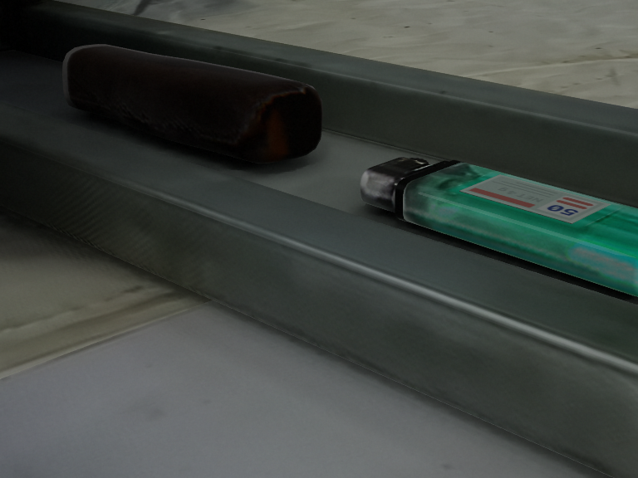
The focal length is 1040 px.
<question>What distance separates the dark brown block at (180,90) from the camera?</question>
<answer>About 11.8 in.</answer>
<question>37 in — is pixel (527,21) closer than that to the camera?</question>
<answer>Yes.</answer>
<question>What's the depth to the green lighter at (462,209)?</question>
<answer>About 9.4 in.</answer>
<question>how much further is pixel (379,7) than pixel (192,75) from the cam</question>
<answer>About 9.7 in.</answer>
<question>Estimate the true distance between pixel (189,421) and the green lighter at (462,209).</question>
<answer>About 3.5 in.</answer>
